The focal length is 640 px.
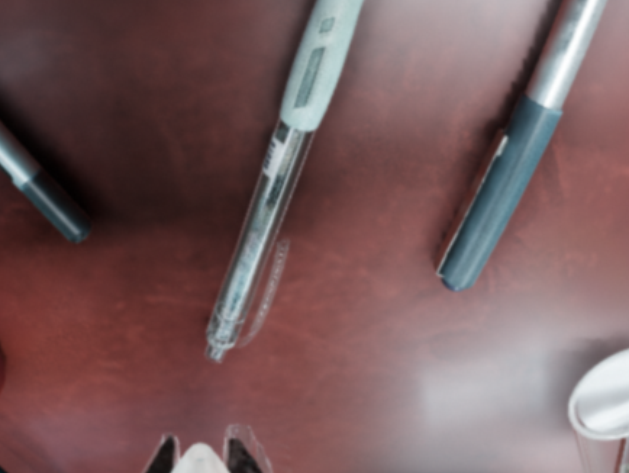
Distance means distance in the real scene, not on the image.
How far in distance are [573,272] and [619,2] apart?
0.080 meters

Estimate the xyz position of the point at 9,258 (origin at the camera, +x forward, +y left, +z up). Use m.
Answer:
(0.188, 0.098, -0.007)

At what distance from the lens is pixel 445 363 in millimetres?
206

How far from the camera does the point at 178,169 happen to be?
0.169m

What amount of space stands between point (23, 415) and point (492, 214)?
195 millimetres

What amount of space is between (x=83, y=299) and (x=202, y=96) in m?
0.083

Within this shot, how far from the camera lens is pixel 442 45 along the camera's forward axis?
149 mm

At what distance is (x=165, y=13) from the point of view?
0.146m

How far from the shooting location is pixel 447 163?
0.166 metres

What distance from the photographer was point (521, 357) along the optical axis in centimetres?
20.4

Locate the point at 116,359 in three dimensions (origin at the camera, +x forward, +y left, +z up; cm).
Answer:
(21.1, 6.8, -4.3)

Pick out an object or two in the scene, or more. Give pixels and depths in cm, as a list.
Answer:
- clear pen (338,21): 13.6 cm

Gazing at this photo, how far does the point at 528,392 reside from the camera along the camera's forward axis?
21.3 centimetres

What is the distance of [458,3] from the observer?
143 millimetres
